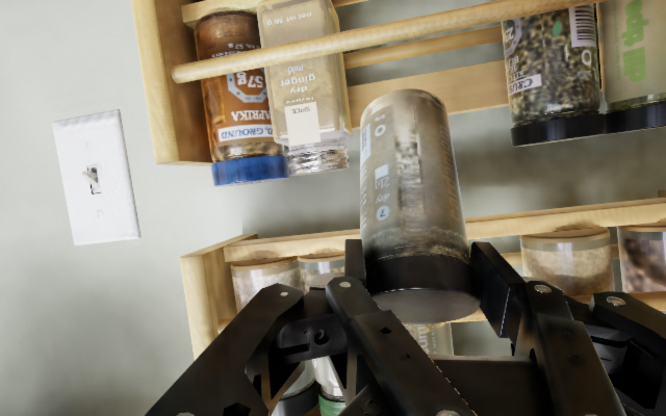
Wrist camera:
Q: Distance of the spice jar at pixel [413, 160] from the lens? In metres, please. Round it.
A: ~0.17 metres
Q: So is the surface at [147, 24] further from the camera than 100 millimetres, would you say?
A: yes
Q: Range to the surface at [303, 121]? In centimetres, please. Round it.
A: ~23 centimetres
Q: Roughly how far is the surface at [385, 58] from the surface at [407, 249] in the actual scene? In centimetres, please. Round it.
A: ~17 centimetres
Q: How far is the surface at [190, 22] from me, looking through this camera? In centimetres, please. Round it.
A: ~25 centimetres
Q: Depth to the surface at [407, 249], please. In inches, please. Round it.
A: ~6 inches
